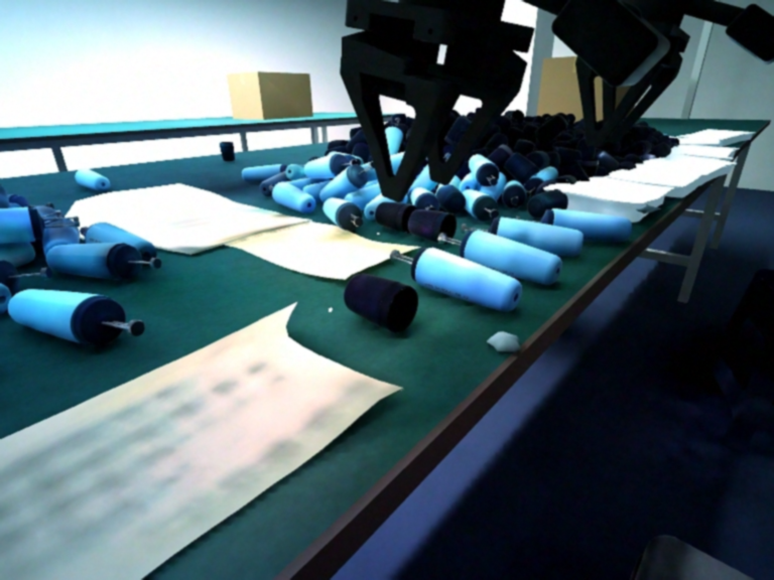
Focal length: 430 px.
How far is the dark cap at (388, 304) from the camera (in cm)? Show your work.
Real span: about 5.7 cm
Endpoints: (344, 290), (416, 314)
Span in the image = sqrt((416 - 344)^2 + (314 - 290)^2) = 76 px
Depth = focal length * real span / span in the image = 430 * 5.7 / 76 = 32.2 cm
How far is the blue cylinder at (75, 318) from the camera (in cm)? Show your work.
Real span: about 3.4 cm
Endpoints: (73, 341), (79, 293)
Span in the image = sqrt((79 - 73)^2 + (341 - 293)^2) = 48 px
Depth = focal length * real span / span in the image = 430 * 3.4 / 48 = 30.5 cm
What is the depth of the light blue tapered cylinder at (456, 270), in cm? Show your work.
Real span: about 3.3 cm
Endpoints: (449, 294), (461, 257)
Span in the image = sqrt((461 - 449)^2 + (294 - 257)^2) = 39 px
Depth = focal length * real span / span in the image = 430 * 3.3 / 39 = 36.4 cm
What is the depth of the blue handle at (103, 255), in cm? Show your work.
Real span: about 3.4 cm
Endpoints: (103, 242), (103, 278)
Span in the image = 278 - 242 = 36 px
Depth = focal length * real span / span in the image = 430 * 3.4 / 36 = 40.6 cm
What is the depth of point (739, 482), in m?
1.116
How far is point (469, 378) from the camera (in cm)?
26.4
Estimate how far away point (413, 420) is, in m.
0.230
